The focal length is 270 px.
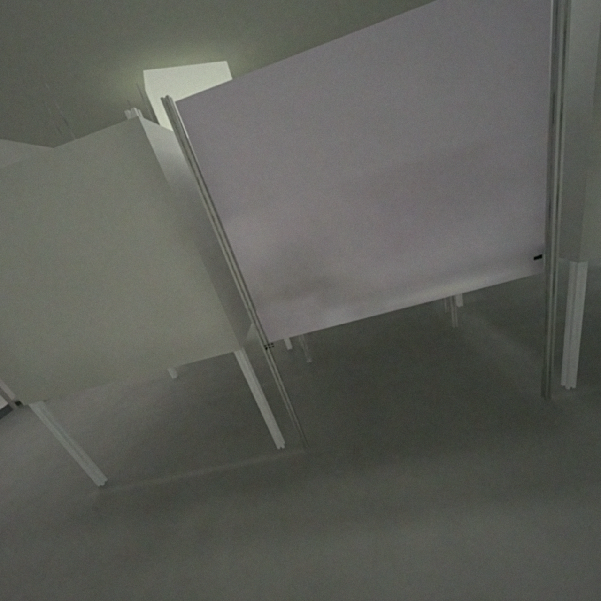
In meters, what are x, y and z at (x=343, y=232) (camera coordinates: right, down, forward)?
(0.172, -0.272, 1.091)

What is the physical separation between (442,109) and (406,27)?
26.3cm

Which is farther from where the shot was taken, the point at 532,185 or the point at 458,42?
the point at 532,185

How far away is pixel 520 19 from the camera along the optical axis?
0.836m

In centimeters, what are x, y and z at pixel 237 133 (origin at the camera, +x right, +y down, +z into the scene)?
(-22.3, -59.3, 96.6)

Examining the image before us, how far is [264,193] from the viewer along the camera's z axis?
1.040 metres

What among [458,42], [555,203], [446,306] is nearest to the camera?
[458,42]

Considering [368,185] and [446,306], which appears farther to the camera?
[446,306]

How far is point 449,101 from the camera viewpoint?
91.9 centimetres

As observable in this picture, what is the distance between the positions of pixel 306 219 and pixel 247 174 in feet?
0.906

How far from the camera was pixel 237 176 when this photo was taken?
1018 millimetres

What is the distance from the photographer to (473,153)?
3.210ft

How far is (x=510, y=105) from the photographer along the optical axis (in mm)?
921

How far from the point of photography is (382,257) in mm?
1127

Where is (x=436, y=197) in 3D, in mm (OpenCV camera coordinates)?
(520, -391, 1038)

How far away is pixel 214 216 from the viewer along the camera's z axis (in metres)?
1.042

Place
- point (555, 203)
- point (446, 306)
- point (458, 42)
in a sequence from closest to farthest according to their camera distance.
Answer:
point (458, 42) < point (555, 203) < point (446, 306)

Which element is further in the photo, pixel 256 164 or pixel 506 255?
pixel 506 255

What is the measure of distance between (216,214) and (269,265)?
0.283 meters

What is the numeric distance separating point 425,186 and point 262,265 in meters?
0.701

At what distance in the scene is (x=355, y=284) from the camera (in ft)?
3.850

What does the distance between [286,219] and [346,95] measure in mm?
455

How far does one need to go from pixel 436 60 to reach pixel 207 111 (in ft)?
2.539
